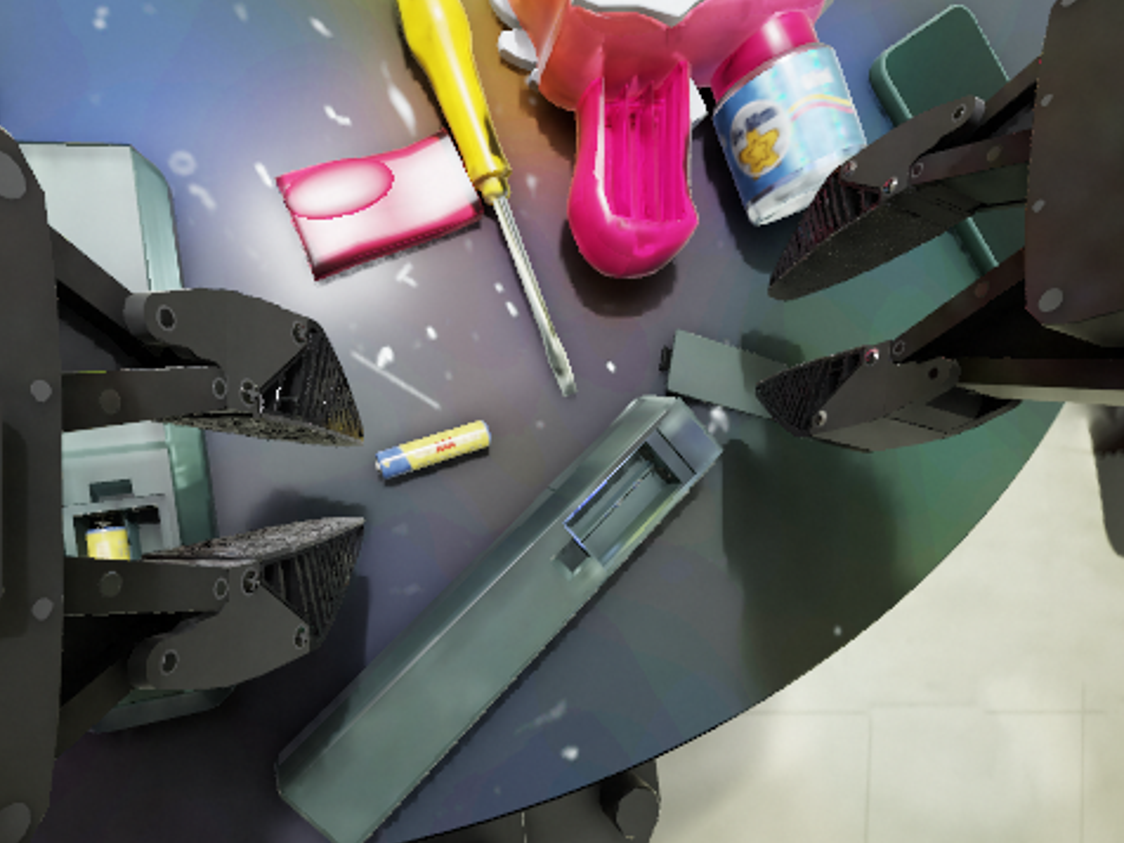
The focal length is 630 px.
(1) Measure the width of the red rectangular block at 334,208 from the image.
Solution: ~3.6cm
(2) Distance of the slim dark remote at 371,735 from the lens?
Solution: ~21.7cm
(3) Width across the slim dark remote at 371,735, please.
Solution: ~4.3cm
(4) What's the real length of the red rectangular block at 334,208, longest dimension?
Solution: ~6.9cm
